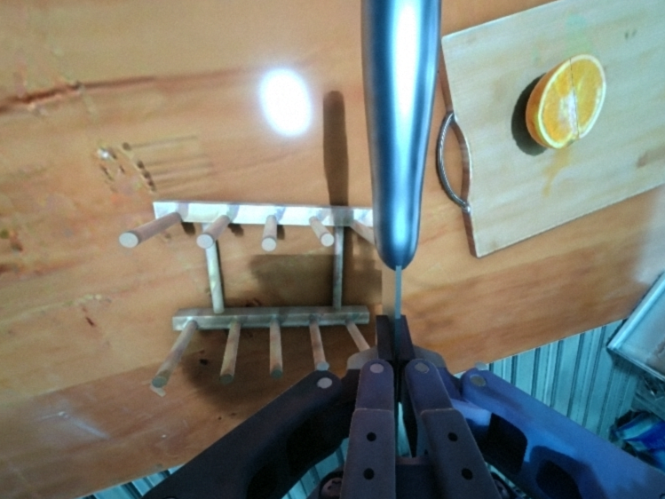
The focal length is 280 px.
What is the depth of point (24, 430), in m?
0.310
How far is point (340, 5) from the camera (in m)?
0.248
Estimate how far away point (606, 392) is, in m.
0.576
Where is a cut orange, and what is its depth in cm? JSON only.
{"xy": [542, 110], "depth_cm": 26.5}
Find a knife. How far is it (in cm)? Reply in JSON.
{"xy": [414, 18], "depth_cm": 7.0}
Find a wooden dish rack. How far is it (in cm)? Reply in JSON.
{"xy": [210, 216], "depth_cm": 26.4}
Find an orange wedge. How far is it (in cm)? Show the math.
Position in the image: (588, 86)
Edges: (585, 53), (593, 123)
Apparent size = √((593 - 585)² + (123 - 53)²) = 70 px
Physical size ≈ 6.5 cm
Depth = focal length · physical size / apparent size = 280 · 6.5 / 70 = 26.0 cm
